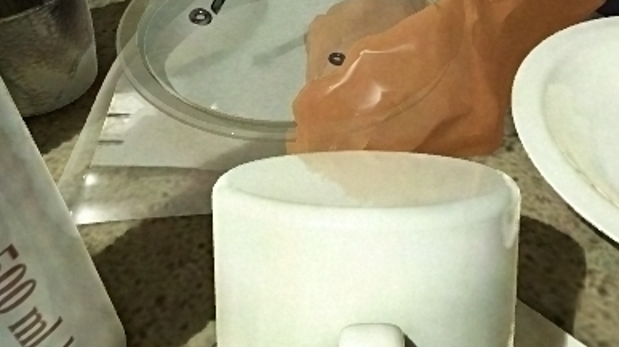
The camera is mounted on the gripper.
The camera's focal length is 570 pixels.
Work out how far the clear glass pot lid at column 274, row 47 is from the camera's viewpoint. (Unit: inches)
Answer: 13.4 inches
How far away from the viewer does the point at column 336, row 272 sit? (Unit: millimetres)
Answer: 139 millimetres
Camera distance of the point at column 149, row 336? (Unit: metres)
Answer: 0.280 metres
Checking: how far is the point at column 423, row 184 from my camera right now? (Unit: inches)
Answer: 6.4 inches
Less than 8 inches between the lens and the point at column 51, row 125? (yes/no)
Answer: No
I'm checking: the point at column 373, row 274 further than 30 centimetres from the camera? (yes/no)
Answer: No
